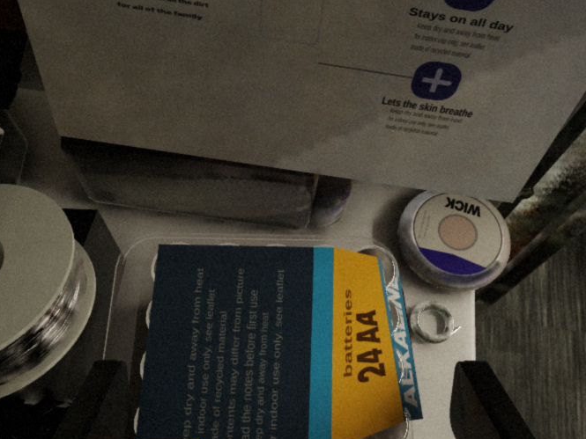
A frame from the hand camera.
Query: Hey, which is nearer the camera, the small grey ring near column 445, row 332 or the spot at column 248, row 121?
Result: The spot at column 248, row 121.
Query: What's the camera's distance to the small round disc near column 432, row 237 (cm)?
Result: 22.0 centimetres.
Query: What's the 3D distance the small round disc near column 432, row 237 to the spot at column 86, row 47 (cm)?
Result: 13.8 centimetres.
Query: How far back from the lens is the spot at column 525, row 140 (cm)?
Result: 16.7 centimetres.
